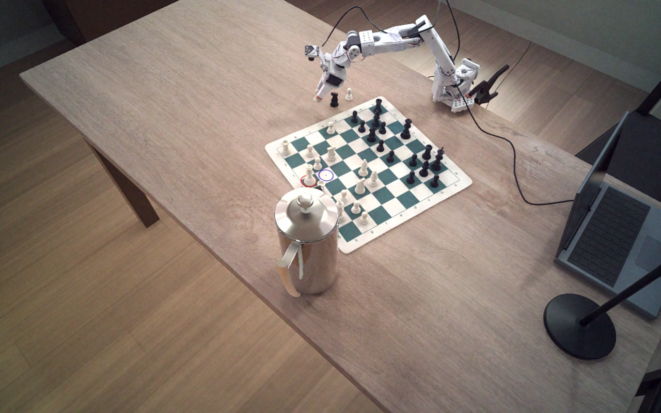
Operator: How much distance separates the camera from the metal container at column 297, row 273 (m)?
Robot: 0.72m
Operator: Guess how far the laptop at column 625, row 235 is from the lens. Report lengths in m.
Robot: 0.84m
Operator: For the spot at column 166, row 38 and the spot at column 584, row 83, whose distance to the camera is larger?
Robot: The spot at column 584, row 83
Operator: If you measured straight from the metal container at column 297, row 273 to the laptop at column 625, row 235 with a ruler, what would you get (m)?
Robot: 0.67m
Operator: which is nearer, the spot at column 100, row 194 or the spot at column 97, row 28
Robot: The spot at column 100, row 194
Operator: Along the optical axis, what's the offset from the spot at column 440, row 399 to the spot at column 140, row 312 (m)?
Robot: 0.85m
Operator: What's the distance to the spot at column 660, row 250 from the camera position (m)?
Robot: 0.82m
